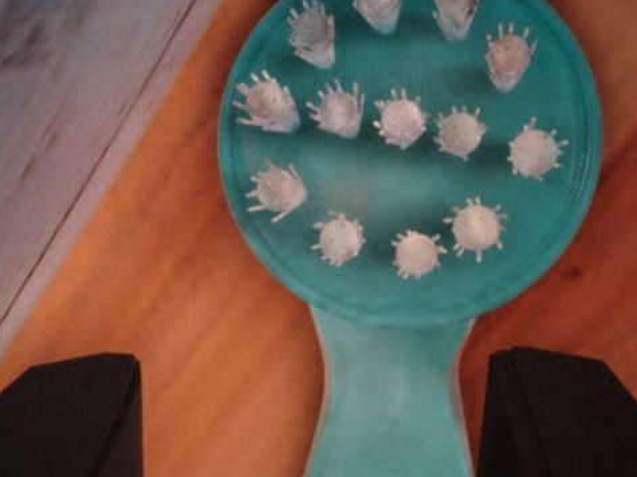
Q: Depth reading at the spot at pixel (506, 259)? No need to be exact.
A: 10 cm
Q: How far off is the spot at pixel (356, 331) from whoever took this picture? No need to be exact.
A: 11 cm
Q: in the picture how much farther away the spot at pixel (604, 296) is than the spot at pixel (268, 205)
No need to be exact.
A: 3 cm
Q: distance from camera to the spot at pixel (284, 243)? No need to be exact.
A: 10 cm
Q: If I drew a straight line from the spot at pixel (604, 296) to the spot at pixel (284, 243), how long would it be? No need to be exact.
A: 4 cm
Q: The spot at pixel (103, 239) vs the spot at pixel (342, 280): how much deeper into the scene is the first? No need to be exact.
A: 3 cm
